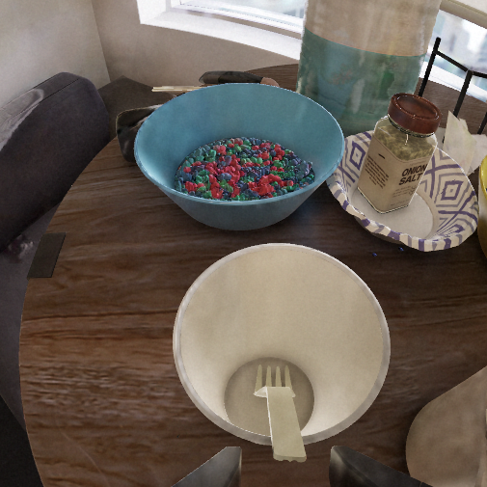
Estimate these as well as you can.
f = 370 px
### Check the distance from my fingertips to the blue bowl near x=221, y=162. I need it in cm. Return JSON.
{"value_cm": 28.9}

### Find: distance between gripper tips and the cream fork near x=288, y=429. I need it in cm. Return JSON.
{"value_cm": 2.2}

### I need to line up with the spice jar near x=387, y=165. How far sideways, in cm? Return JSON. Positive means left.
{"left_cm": -10.2}

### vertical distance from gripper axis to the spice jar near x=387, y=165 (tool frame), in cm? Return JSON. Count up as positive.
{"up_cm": 14.4}

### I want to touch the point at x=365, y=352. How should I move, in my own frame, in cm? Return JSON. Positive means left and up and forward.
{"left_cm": -4.1, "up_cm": 1.8, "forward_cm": 6.6}

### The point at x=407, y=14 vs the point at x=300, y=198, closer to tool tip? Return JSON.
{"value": "point at x=300, y=198"}

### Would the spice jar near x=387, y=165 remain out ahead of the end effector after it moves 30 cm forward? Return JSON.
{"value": false}

